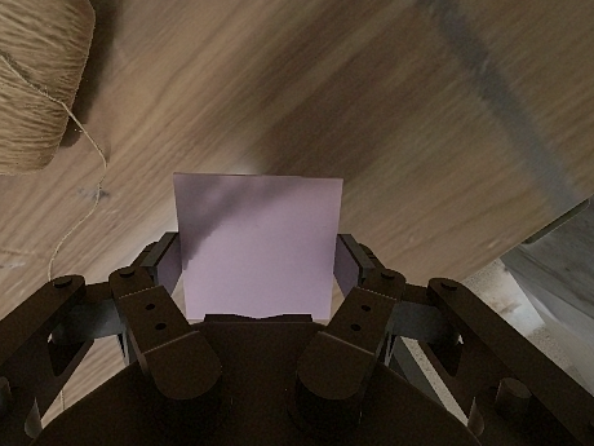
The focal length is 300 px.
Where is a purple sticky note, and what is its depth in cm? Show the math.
Position in the image: (270, 254)
Endpoints: (181, 245), (335, 250)
Size in the image = √((335 - 181)² + (250 - 245)²) = 154 px
Actual size ≈ 7.6 cm
Distance = focal length · actual size / size in the image = 300 · 7.6 / 154 = 14.8 cm
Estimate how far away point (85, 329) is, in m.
0.10
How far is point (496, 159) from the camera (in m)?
0.22
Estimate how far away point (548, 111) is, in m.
0.21
